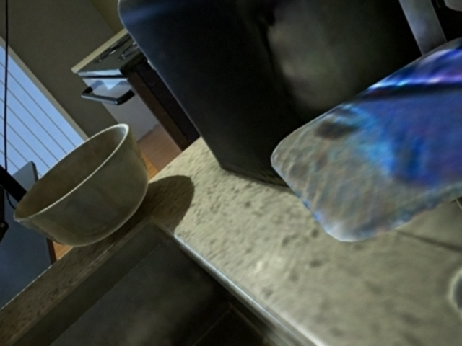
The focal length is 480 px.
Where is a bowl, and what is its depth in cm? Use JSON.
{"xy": [60, 206], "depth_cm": 46.1}
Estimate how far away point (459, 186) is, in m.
0.16
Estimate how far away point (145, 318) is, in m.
0.55
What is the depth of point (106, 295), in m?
0.52
